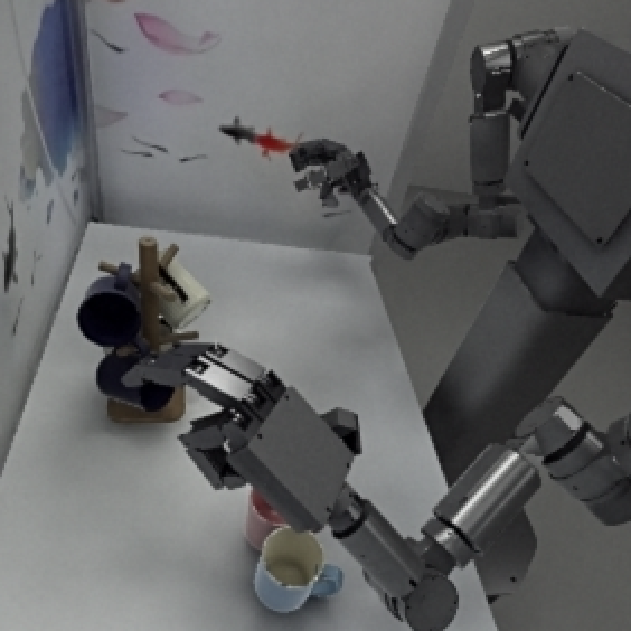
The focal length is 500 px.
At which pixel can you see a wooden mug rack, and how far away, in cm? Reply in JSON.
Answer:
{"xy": [153, 292], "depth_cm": 69.8}

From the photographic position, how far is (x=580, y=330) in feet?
2.61

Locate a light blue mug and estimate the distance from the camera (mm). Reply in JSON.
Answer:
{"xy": [276, 585], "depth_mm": 578}

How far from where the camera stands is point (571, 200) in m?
0.69

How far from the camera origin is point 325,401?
3.087 feet

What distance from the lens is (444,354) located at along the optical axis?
7.608ft

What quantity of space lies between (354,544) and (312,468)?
0.282 ft

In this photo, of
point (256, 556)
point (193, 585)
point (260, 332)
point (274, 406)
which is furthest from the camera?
point (260, 332)

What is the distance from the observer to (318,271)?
127.3cm

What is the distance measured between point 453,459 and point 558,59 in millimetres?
710

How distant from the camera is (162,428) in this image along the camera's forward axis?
81.7 cm

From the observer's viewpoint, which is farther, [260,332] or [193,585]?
[260,332]

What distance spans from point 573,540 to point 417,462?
120.1 centimetres

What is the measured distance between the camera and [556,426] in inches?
22.20

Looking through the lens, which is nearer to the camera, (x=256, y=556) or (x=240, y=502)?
(x=256, y=556)

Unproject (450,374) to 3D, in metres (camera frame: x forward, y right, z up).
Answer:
(0.994, 0.270, -0.122)

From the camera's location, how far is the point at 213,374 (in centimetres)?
45.3

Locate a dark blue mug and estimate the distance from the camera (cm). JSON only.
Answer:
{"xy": [110, 312], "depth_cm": 76.0}

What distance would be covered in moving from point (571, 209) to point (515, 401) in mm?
364

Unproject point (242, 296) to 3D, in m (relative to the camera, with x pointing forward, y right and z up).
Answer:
(1.132, -0.163, 0.037)
